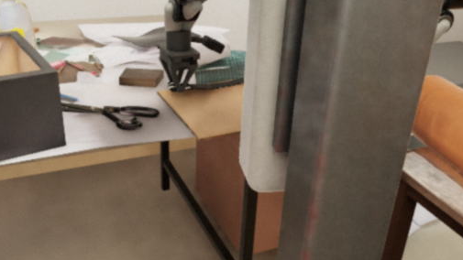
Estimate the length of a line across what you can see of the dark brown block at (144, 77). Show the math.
Actual span ≈ 10.2 cm
Endpoints: (120, 76), (162, 78)
Apparent span = √((162 - 120)² + (78 - 76)²) = 42 px
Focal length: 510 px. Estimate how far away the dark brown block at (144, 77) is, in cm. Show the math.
Depth = focal length · actual span / apparent span = 510 · 10.2 / 42 = 123.9 cm
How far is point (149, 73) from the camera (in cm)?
126.3
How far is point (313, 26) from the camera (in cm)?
52.5
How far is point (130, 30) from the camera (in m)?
1.58
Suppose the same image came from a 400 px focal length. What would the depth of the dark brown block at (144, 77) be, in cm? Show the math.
Depth = focal length · actual span / apparent span = 400 · 10.2 / 42 = 97.1 cm
